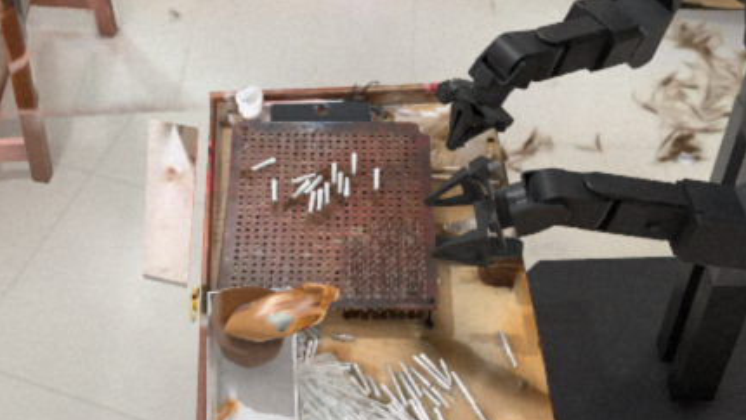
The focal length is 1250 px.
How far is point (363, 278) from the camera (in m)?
1.847
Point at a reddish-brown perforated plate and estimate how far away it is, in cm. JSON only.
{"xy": [401, 250], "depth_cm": 187.8}
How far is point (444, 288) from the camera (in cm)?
191.0
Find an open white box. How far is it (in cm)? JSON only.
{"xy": [252, 323], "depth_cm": 168.4}
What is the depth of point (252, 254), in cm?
189.6
